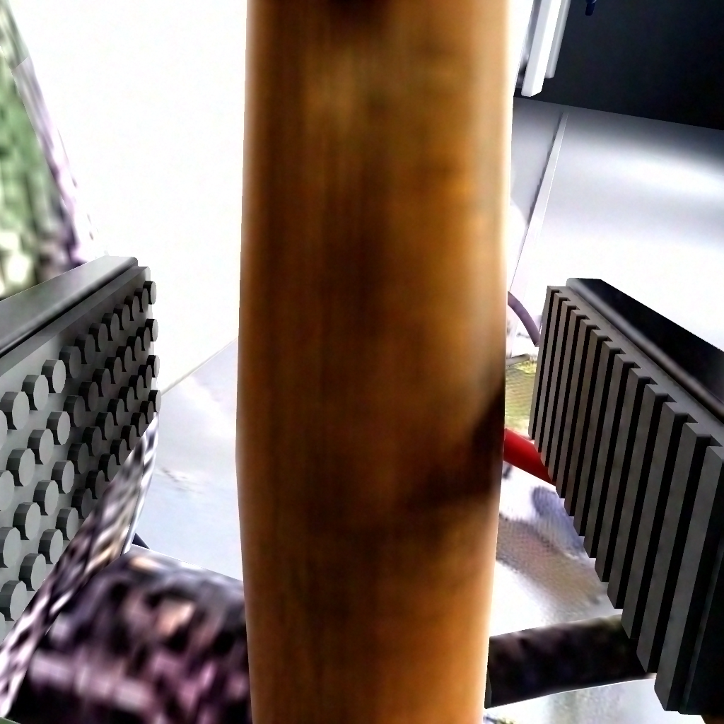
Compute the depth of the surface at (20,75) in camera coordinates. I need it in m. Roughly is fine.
0.11 meters
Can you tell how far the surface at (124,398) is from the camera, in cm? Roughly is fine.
9 centimeters
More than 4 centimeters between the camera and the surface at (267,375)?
yes
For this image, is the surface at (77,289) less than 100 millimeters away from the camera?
yes
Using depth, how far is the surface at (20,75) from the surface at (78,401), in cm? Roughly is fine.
7 centimeters
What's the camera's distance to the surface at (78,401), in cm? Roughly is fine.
7 centimeters
